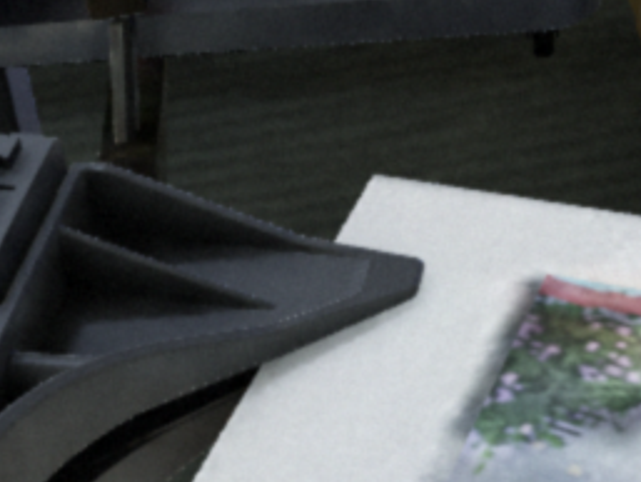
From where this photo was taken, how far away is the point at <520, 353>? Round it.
48 centimeters

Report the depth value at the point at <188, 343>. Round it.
47 centimeters

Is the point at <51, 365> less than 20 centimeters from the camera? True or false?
False

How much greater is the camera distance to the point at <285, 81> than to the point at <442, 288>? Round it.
165 centimeters

